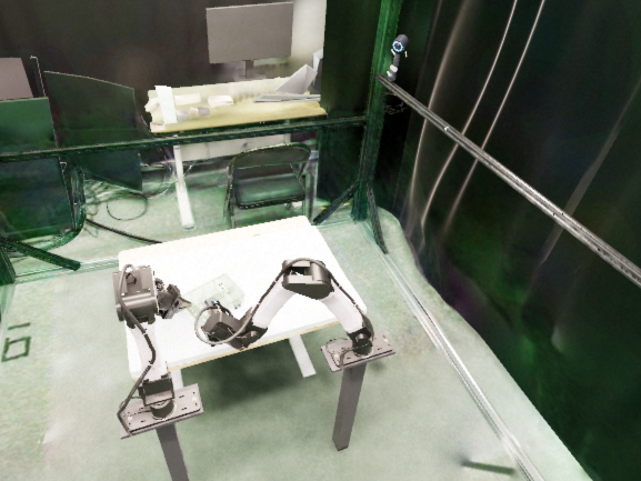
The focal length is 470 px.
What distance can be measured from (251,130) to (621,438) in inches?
78.95

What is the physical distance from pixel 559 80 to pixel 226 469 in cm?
190.3

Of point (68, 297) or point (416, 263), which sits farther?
point (416, 263)

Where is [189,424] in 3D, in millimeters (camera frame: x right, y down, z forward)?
(-549, 768, 1950)

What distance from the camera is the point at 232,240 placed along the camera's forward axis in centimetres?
192.3

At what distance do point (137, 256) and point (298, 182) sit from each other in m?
1.081

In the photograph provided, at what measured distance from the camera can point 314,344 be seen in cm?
229.8

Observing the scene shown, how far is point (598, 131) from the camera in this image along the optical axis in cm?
156.4

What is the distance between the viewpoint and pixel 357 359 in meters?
1.475

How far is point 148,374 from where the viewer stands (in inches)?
47.10

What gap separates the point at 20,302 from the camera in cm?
236.4

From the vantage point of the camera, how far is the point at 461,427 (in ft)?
6.677

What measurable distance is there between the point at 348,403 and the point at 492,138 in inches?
47.80

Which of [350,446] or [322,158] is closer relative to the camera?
[350,446]

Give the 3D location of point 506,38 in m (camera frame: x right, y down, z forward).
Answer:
(0.723, -0.791, 1.823)

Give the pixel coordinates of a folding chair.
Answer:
(246, 171)

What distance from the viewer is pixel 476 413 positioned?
208.7 centimetres
